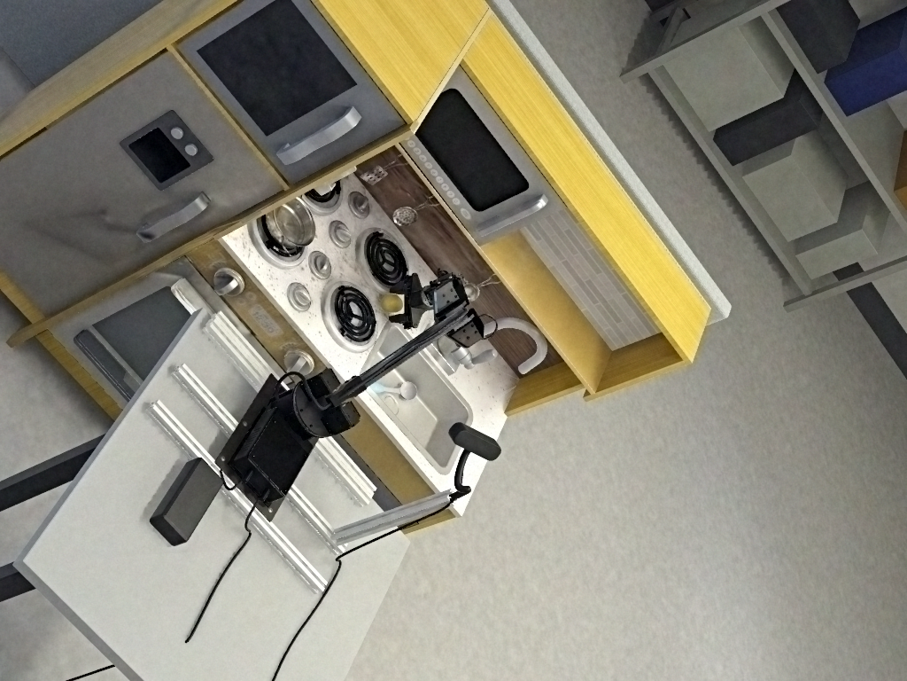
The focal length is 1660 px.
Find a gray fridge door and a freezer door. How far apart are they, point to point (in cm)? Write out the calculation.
Gray fridge door: at (166, 182), depth ≈ 276.5 cm
Freezer door: at (318, 94), depth ≈ 255.0 cm
Gap across the image ≈ 29.5 cm
Depth gap = 276.5 - 255.0 = 21.5 cm
Distance = √(gap across the image² + depth gap²) = √(29.5² + 21.5²) = 36.5 cm
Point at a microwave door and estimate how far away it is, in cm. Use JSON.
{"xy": [509, 199], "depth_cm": 283.1}
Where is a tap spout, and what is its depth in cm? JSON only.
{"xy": [539, 355], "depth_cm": 305.8}
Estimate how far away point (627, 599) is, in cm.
440.3
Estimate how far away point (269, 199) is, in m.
2.71
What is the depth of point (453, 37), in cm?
267.8
